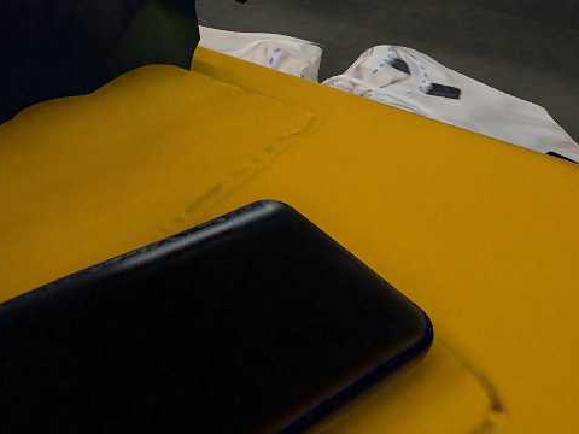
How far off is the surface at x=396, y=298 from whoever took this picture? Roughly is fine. 18cm
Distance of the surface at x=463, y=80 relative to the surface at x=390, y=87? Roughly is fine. 13cm
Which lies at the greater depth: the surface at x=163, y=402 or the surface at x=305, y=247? the surface at x=305, y=247
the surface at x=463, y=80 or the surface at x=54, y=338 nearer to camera the surface at x=54, y=338
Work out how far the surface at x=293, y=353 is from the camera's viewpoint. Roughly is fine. 16cm
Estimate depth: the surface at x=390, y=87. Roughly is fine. 61cm
